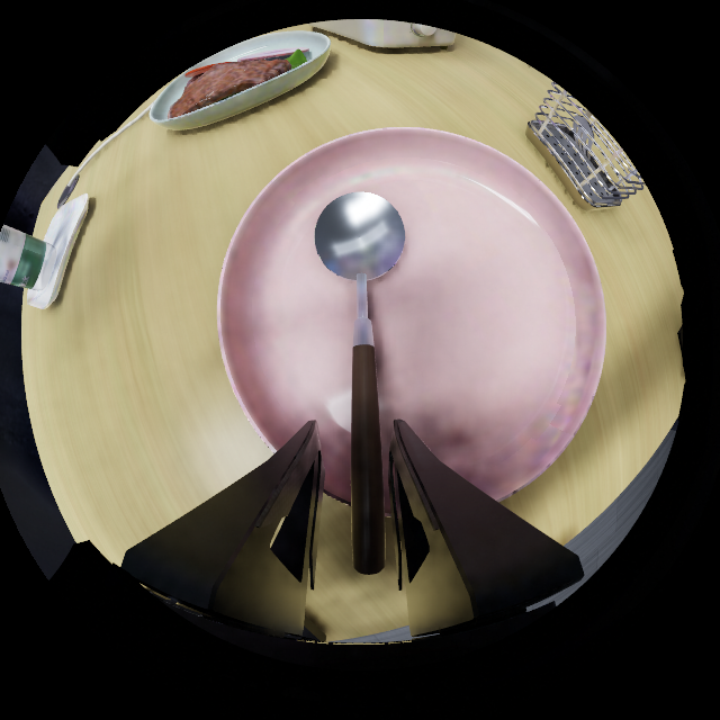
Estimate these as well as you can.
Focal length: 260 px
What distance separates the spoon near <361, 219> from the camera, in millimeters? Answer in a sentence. The distance between the lens and the spoon near <361, 219> is 131 mm.
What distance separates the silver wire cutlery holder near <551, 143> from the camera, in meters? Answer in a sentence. The estimated depth of the silver wire cutlery holder near <551, 143> from the camera is 0.131 m.
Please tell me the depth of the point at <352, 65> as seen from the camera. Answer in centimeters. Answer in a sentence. Along the camera's viewing axis, the point at <352, 65> is 14.9 cm out.
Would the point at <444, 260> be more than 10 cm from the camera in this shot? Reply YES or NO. YES
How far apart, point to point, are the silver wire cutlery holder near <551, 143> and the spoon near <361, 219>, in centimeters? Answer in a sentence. The segment joining the silver wire cutlery holder near <551, 143> and the spoon near <361, 219> has a length of 20.4 cm.
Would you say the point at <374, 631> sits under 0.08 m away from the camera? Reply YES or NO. NO
